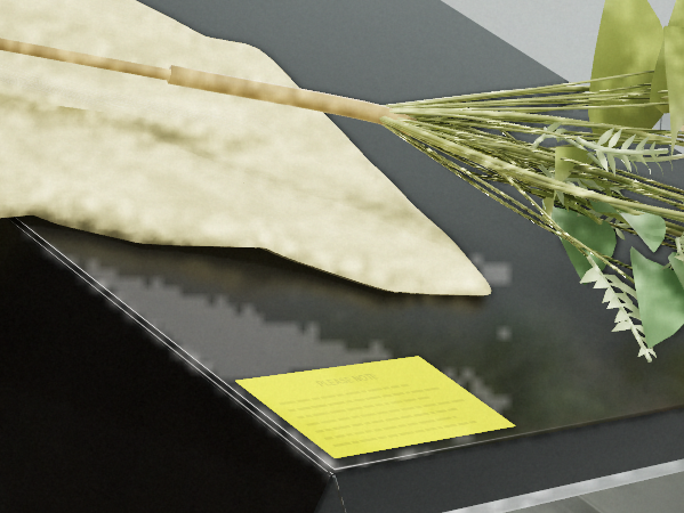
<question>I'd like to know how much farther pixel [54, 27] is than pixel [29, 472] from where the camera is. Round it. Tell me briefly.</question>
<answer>Around 6 inches, I think.</answer>
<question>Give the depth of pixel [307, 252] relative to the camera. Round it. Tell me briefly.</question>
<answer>About 27 inches from the camera.</answer>
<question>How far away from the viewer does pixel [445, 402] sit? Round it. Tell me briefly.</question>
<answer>Maybe 25 inches.</answer>
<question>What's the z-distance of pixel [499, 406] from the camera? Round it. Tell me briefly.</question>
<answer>I'd estimate 26 inches.</answer>
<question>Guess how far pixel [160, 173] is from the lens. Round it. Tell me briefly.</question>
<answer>The camera is 27 inches from pixel [160, 173].</answer>
